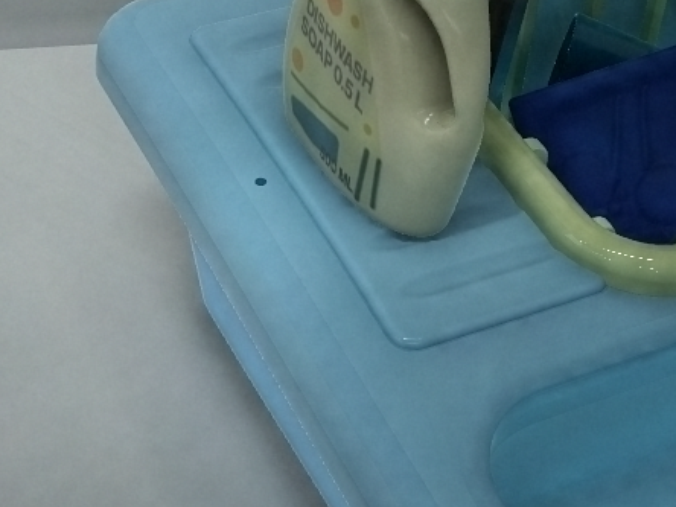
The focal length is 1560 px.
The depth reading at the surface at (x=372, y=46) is 13 inches.
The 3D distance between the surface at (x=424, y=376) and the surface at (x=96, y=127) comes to 9 inches.
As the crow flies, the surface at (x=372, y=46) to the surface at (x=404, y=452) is 3 inches.
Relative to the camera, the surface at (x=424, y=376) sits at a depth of 13 inches.
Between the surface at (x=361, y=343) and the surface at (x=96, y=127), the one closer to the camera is the surface at (x=361, y=343).
